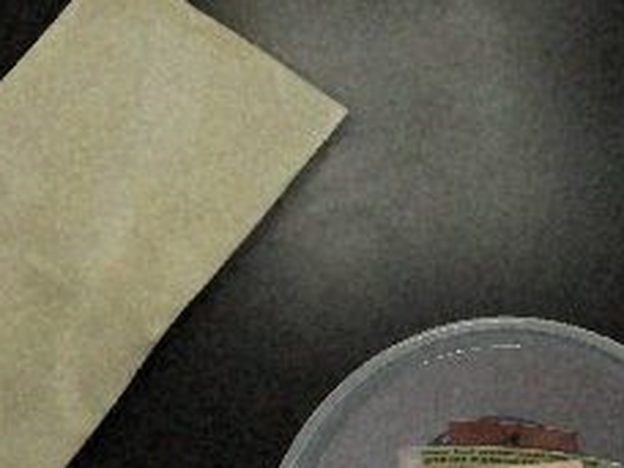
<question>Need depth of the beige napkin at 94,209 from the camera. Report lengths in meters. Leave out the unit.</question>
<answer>0.31</answer>
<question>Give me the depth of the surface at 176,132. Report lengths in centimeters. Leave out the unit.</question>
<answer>31</answer>
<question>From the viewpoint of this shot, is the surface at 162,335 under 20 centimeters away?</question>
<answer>no</answer>
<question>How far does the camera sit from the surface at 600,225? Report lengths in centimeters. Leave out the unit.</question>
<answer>28</answer>
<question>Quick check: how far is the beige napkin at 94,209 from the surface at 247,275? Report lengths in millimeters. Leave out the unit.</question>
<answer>57</answer>
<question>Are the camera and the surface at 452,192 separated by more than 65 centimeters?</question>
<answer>no</answer>
